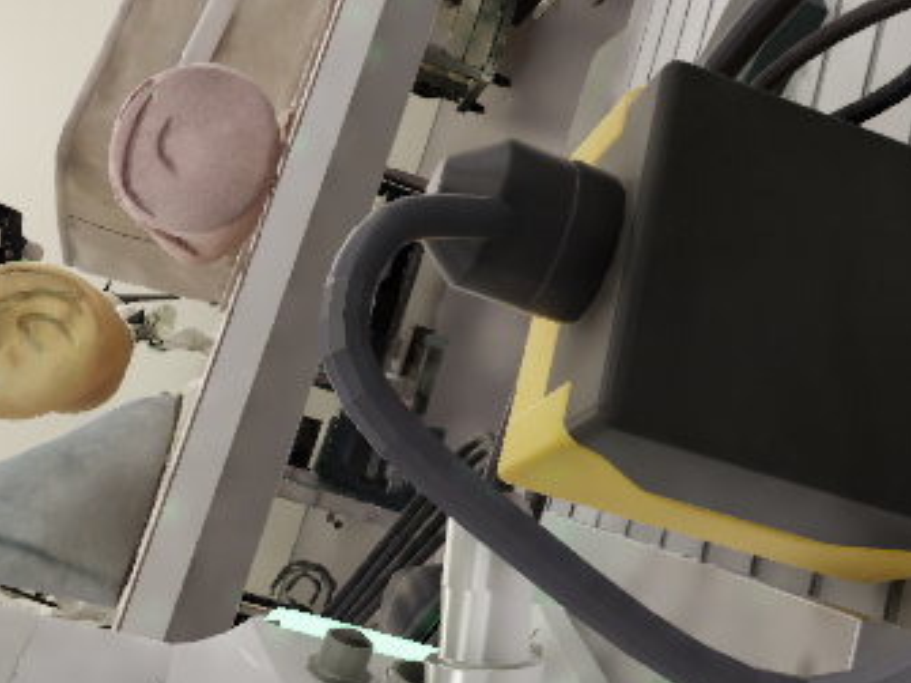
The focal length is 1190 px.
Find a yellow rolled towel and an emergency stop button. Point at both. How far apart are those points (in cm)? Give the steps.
Yellow rolled towel: at (1, 319), depth: about 64.1 cm
Emergency stop button: at (659, 265), depth: about 19.0 cm
Gap across the image: about 31.5 cm
Depth gap = 64.1 - 19.0 = 45.1 cm
Straight-line distance = sqrt(gap across the image^2 + depth gap^2) = sqrt(31.5^2 + 45.1^2) = 55.0 cm
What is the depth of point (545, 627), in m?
0.339
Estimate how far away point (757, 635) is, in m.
0.246
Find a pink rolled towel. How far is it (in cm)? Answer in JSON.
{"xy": [216, 183], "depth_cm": 54.6}
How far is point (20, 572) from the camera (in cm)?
87.5
